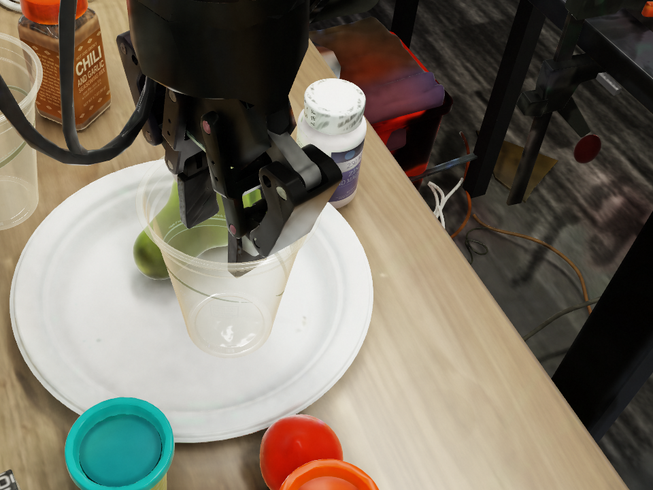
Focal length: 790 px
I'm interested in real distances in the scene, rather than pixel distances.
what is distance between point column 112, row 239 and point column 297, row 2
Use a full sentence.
distance from point column 112, row 239 to point column 297, row 2 is roughly 10.9 in
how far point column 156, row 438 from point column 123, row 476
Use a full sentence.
The vector from point column 156, row 438 to point column 123, row 476 has a length of 0.9 in.
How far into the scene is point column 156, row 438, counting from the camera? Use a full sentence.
Point column 156, row 438 has a depth from the camera of 15.1 in.
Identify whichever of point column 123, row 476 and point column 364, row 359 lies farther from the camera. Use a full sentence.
Between point column 123, row 476 and point column 364, row 359, the one lying at greater depth is point column 364, row 359.
